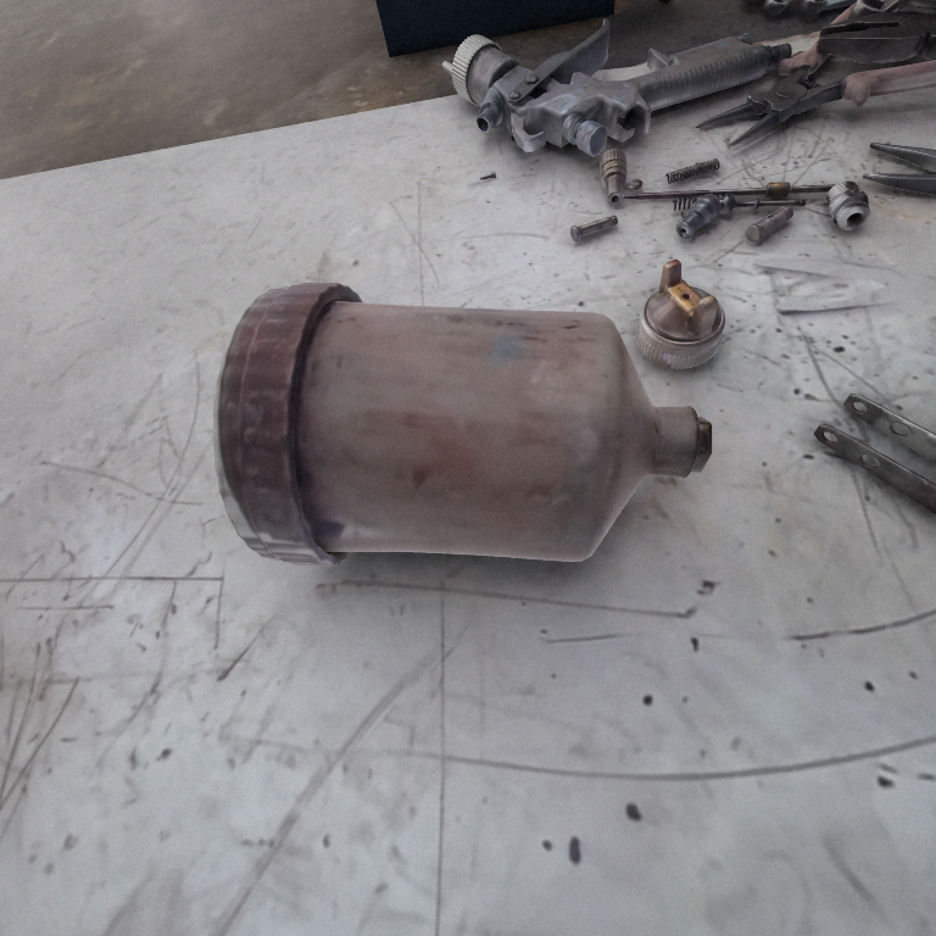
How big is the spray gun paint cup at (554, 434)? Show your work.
True span ≈ 12.6 cm
Edges: (293, 424), (711, 441)
Span in the image = √((711 − 293)² + (441 − 424)²) = 418 px
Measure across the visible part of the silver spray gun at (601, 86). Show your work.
True span ≈ 18.1 cm
Edges: (477, 117), (770, 46)
Span in the image = √((770 − 477)² + (117 − 46)²) = 301 px
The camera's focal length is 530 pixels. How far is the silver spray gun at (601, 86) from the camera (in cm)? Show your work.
Depth = focal length × true span ÷ span in the image = 530 × 18.1 ÷ 301 = 31.9 cm
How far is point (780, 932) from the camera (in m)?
0.143
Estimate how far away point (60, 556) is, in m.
0.239
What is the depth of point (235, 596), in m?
0.216
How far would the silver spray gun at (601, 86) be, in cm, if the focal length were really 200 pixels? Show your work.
Depth = focal length × true span ÷ span in the image = 200 × 18.1 ÷ 301 = 12.0 cm
